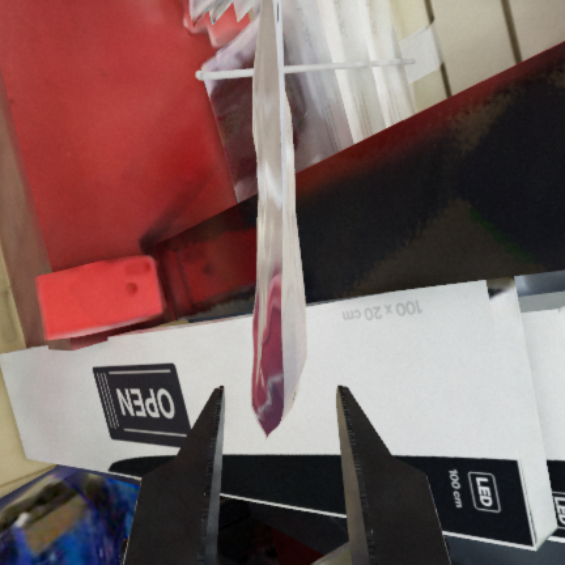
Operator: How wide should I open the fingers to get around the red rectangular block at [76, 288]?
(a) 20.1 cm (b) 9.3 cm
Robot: (b)
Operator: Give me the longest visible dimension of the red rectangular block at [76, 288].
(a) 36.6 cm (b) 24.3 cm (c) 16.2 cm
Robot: (c)
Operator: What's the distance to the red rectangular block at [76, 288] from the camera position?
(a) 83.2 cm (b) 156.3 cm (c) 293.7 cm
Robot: (a)
